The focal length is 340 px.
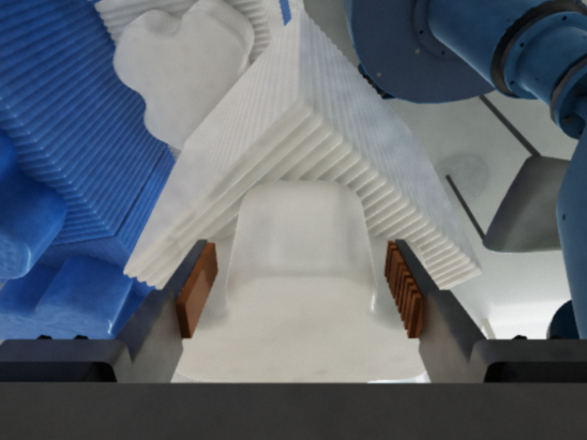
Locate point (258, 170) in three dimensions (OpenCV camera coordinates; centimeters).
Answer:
(-1.5, -2.2, 15.2)

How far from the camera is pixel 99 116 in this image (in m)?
0.302

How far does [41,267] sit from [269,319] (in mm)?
290

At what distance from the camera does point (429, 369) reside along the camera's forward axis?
0.330ft

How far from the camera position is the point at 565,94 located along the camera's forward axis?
1.426ft

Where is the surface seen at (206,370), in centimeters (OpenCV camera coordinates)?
(-4.4, 7.6, 17.7)

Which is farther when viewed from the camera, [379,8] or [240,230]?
[379,8]

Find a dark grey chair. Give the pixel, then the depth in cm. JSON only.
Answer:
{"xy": [525, 207], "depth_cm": 106.8}

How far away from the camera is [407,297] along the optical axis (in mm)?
112

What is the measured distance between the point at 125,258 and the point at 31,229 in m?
0.088

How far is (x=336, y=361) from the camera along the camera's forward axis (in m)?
0.167

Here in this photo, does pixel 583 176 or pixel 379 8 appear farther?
pixel 379 8

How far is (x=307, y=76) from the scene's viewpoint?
152 millimetres

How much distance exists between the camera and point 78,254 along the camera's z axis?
31.8 cm

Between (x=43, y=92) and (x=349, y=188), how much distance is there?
0.236 metres

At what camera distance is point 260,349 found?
0.160 meters

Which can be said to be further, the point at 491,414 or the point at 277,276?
the point at 277,276

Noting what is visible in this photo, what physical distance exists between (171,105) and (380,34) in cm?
76.9
